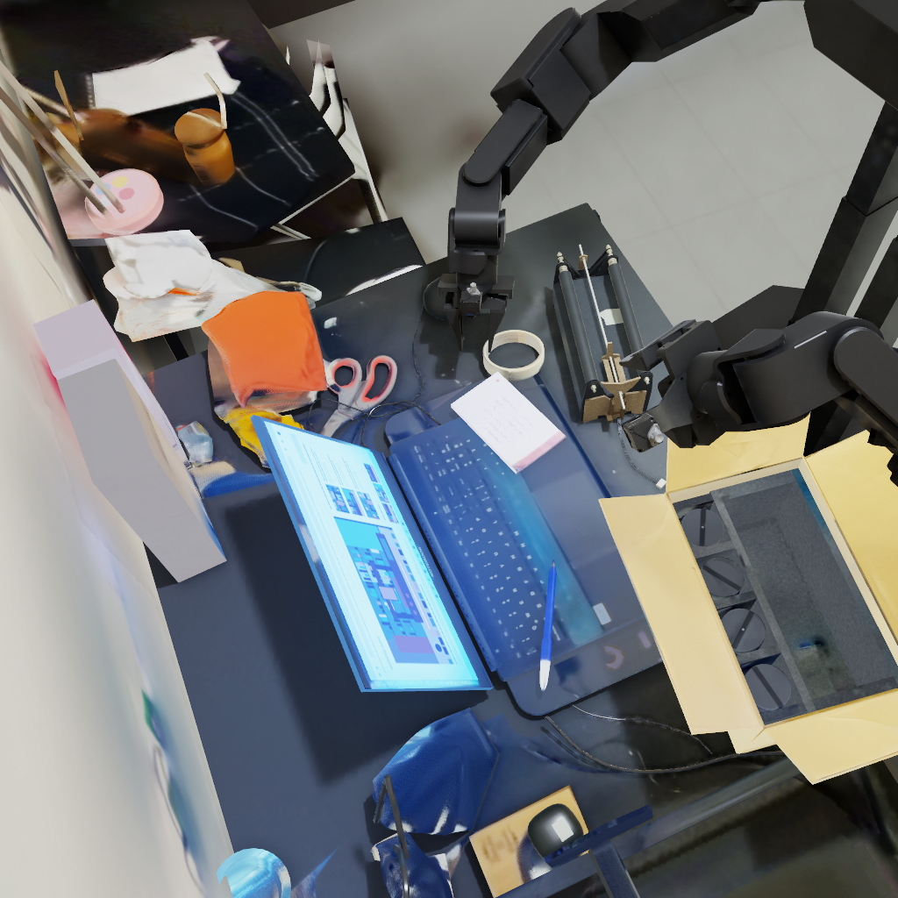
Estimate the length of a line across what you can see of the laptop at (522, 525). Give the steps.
Actual size ~ 31.3 cm
Opposite edges: (479, 436), (581, 646)
Apparent size = sqrt((581 - 479)**2 + (646 - 436)**2) = 233 px
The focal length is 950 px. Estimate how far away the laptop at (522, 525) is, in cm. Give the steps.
Distance from the camera = focal length * actual size / apparent size = 950 * 31.3 / 233 = 127.6 cm
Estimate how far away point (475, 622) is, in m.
1.161
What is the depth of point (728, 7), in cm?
113.2
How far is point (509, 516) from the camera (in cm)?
123.1
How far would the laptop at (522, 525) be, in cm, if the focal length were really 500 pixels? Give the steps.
Distance from the camera = focal length * actual size / apparent size = 500 * 31.3 / 233 = 67.2 cm
